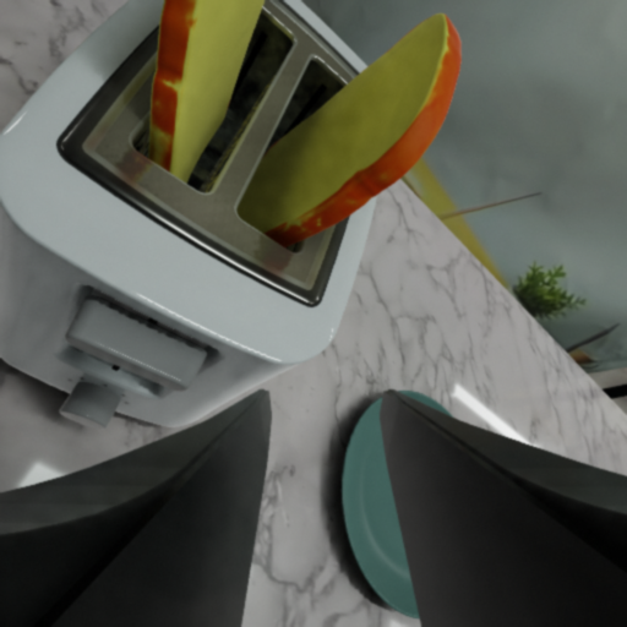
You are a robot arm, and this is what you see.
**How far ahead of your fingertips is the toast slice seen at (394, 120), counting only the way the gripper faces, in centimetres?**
8.4 centimetres or so.

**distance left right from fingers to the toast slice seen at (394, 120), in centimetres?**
It comes to 2.5 centimetres to the right.

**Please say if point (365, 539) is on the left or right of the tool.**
Right, no doubt.

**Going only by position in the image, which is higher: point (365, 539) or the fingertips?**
In the image, the fingertips appear higher than point (365, 539).

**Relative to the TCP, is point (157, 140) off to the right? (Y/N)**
N.

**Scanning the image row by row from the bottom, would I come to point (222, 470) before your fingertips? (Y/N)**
Y.

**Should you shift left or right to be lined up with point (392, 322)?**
right

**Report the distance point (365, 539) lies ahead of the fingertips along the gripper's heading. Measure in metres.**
Something like 0.062 metres.

